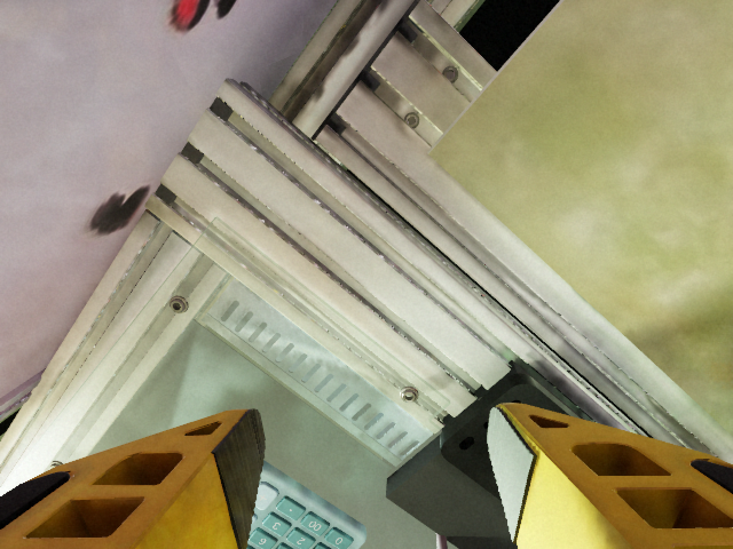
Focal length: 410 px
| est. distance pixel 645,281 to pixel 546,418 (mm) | 188 |
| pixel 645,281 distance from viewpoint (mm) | 224 |
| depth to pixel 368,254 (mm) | 235 |
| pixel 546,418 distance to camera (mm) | 80 |
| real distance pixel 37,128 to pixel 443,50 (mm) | 181 |
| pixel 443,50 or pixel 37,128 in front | pixel 37,128 |
